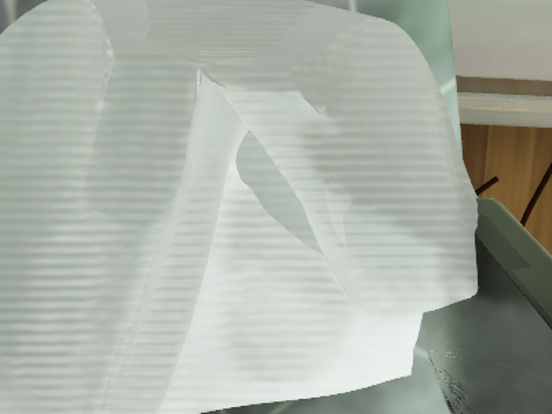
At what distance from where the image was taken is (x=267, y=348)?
14.3 centimetres

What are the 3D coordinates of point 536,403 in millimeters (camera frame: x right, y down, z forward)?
(22, 17, 80)

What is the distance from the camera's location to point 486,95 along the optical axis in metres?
0.96

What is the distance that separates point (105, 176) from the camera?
0.07m

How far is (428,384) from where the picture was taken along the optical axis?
0.645 ft

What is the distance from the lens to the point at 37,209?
0.08 m

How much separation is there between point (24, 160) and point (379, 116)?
0.04 meters

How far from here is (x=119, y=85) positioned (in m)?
0.07

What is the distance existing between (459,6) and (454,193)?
10.90 inches

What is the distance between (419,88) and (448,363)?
3.4 cm

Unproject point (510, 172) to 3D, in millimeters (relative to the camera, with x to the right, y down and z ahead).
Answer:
(279, -42, 1093)

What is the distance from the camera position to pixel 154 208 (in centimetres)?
6.9

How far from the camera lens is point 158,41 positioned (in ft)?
0.24

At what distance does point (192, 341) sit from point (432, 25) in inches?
3.61

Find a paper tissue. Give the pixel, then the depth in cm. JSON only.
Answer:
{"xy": [103, 260], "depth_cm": 7.1}
